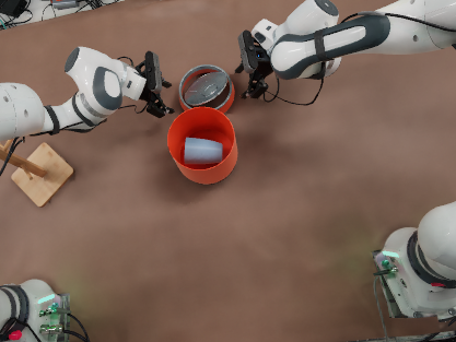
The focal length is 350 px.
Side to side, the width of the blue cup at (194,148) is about 72 mm.
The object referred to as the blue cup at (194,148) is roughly 109 mm long.
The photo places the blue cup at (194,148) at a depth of 977 mm.
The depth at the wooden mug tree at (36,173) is 1082 mm.
